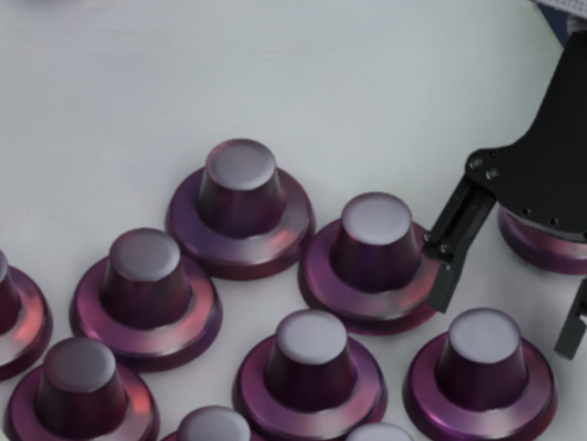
lens-to-spot at pixel (107, 296) distance: 2.2 metres
lens-to-spot at pixel (457, 217) distance: 2.2 metres
lens-to-spot at pixel (404, 208) distance: 2.3 metres
lens-to-spot at pixel (548, 290) distance: 2.3 metres
lens-to-spot at pixel (17, 142) distance: 2.3 metres
lens-to-spot at pixel (576, 440) distance: 2.2 metres
